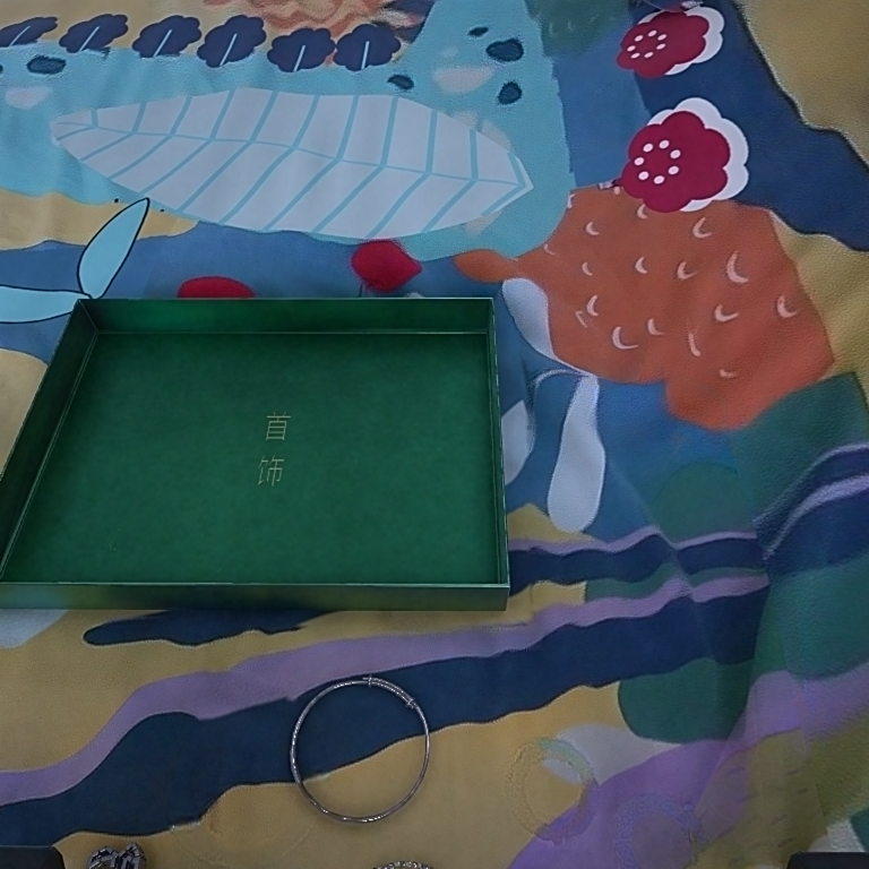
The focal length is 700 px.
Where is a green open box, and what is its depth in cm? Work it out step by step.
Location: (364, 512)
Endpoints: (9, 454), (503, 454)
Apparent span = 503 - 9 = 494 px
Real span ≈ 30.7 cm
Distance from the camera = focal length * real span / apparent span = 700 * 30.7 / 494 = 43.5 cm
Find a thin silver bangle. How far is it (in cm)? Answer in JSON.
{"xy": [317, 806], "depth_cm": 33.5}
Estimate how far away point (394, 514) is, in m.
0.431
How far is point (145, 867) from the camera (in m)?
0.322
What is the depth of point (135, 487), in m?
0.444
